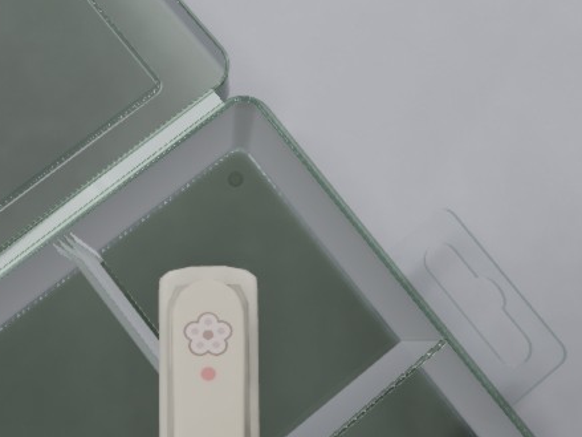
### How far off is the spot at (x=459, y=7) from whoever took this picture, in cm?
around 22.0 cm

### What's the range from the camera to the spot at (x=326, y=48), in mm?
around 215 mm

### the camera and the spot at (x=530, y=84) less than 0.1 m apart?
no

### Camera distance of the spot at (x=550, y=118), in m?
around 0.218 m

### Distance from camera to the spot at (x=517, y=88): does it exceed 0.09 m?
yes

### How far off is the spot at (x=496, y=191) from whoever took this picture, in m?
around 0.214 m

